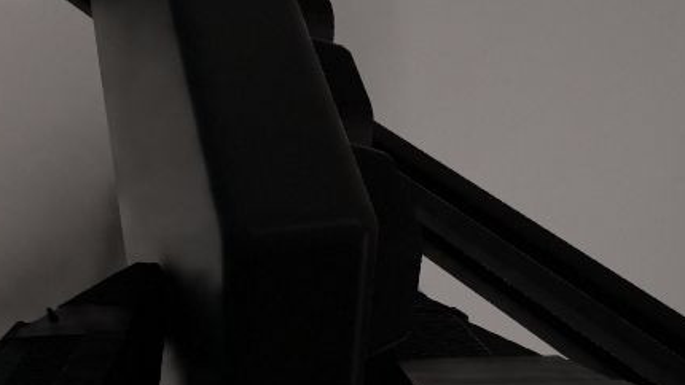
am i right that pixel [179, 376] is further from camera than pixel [191, 27]
A) Yes
B) No
Answer: A
Estimate the depth separation of pixel [384, 21] relative to pixel [94, 291].
A) 166.9 centimetres
B) 105.8 centimetres
Answer: A
What's the depth to pixel [360, 159]?
A) 55.9 centimetres
B) 26.3 centimetres
C) 12.4 centimetres
D) 118.4 centimetres
Answer: C
What's the distance to pixel [137, 264] from the camera position?
A) 16.9 centimetres
B) 39.3 centimetres
C) 25.7 centimetres
D) 11.1 centimetres
Answer: A
What's the distance from my viewpoint to pixel [18, 72]?
A) 149.7 centimetres
B) 105.7 centimetres
C) 212.2 centimetres
D) 300.8 centimetres
Answer: A
Kindly provide the distance between pixel [360, 159] and pixel [191, 27].
A) 4.4 centimetres
B) 2.0 centimetres
Answer: B
